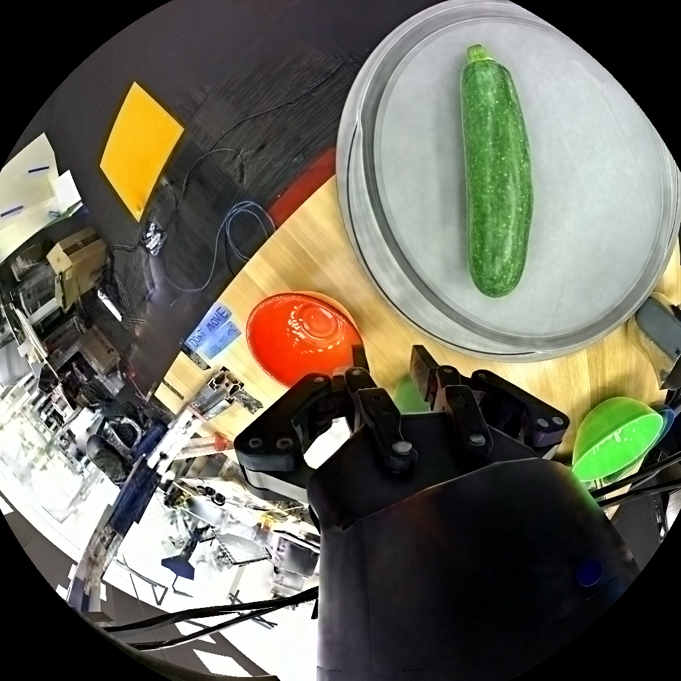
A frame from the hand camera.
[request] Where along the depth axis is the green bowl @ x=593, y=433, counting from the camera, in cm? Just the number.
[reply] 19.7
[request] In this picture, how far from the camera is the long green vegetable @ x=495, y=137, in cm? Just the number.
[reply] 9.9
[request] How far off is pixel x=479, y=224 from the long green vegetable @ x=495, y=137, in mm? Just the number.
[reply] 58
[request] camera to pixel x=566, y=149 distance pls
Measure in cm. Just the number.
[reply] 10.6
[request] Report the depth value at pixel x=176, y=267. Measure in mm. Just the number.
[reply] 1216
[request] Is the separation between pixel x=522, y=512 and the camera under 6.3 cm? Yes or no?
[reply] yes
